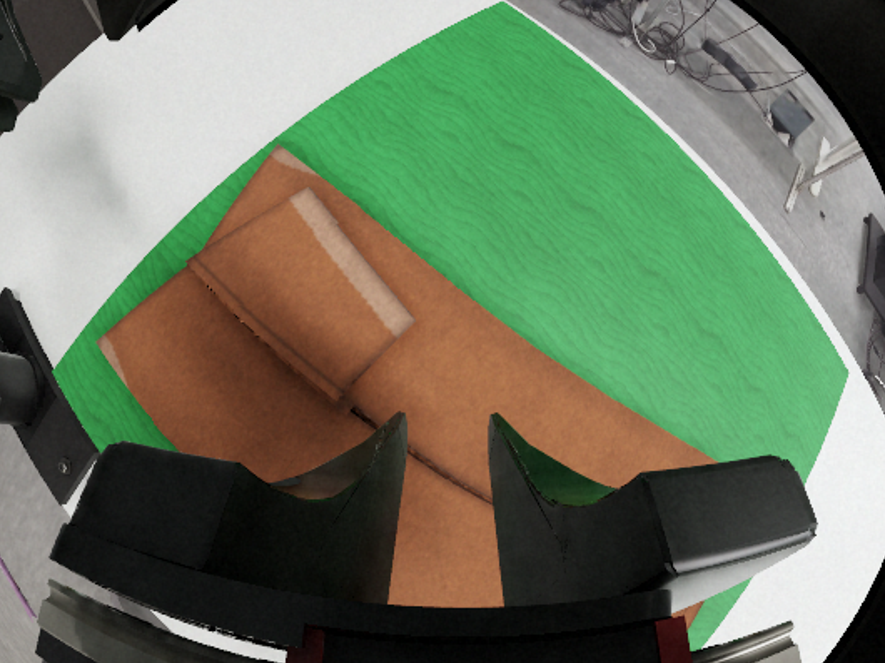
Where is the spot at (x=443, y=52) left-right relative to the gripper fingers, and how far?
left by 0.010 metres
The spot at (x=443, y=52) — depth?
[a] 0.490 metres [b] 0.280 metres [c] 0.859 metres [d] 0.160 metres
b
How far forward must the end effector still travel before its fingertips draw even with the spot at (x=381, y=249)?
[a] 0.068 metres [b] 0.042 metres [c] 0.111 metres
c
